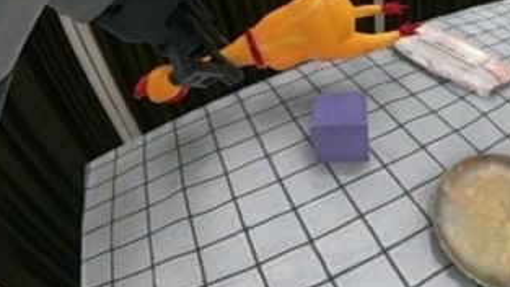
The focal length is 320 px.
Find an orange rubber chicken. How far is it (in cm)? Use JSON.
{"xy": [294, 43], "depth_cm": 30.1}
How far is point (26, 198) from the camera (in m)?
0.423
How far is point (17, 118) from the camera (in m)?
0.401
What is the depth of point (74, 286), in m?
0.530
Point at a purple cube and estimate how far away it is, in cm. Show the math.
Pixel: (349, 142)
Edges: (337, 93), (340, 162)
Size in the image = √((340 − 337)² + (162 − 93)²) = 69 px
Actual size ≈ 6.6 cm
Distance from the camera = focal length × actual size / size in the image = 320 × 6.6 / 69 = 30.6 cm
